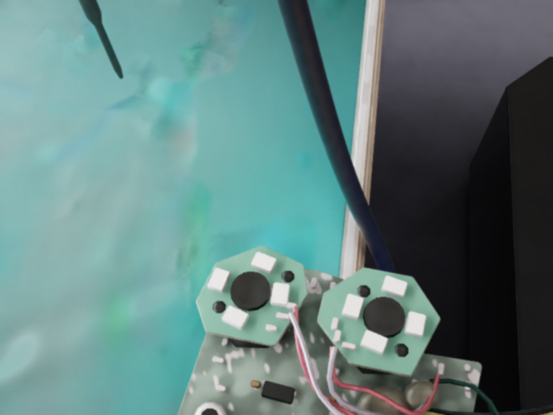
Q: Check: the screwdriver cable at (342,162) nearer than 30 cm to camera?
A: yes
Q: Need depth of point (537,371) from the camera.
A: 67.6 cm
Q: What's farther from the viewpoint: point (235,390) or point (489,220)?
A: point (489,220)
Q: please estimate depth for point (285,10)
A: 12.2 cm
